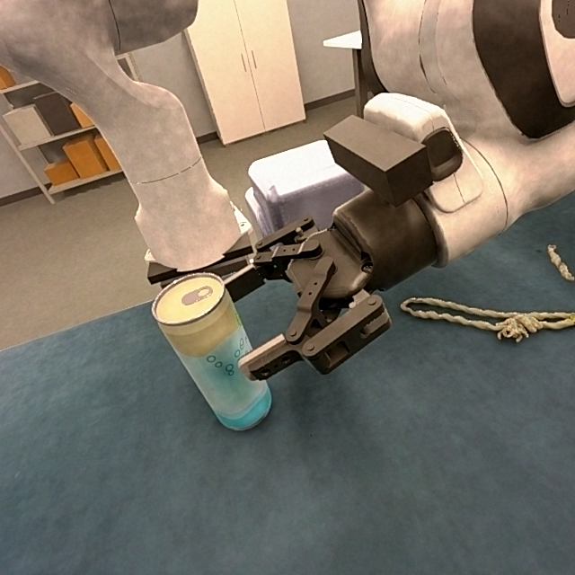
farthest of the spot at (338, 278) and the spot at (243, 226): spot at (243, 226)
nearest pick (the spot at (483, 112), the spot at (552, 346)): spot at (483, 112)
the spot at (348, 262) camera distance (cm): 25.1
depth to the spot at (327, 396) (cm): 33.1
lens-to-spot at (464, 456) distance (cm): 26.7
